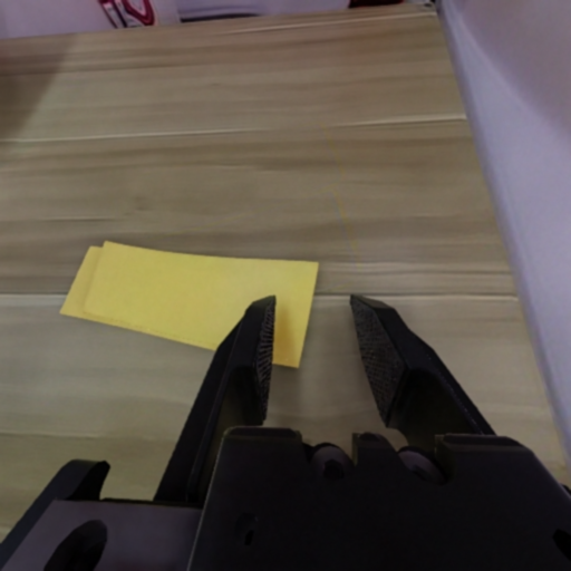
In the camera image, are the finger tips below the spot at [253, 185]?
Yes
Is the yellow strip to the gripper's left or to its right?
Left
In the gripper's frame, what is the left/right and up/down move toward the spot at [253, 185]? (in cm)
Left: 4.0 centimetres; up: 4.7 centimetres
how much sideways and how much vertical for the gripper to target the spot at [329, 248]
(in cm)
Right: 1.5 centimetres; up: 1.2 centimetres
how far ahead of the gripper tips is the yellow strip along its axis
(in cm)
Approximately 1.8 centimetres
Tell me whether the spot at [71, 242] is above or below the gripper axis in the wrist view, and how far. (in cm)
Up: 1.1 centimetres
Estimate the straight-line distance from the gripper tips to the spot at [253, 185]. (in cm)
Approximately 10.2 centimetres
